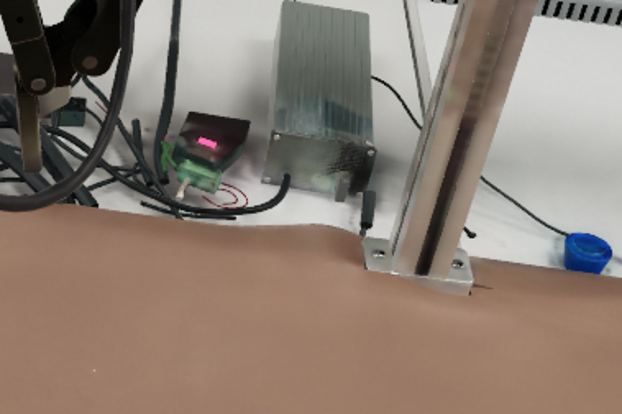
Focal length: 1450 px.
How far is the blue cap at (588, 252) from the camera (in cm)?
105.7
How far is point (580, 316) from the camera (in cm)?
105.6
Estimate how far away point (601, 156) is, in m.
1.246
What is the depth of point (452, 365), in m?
0.994
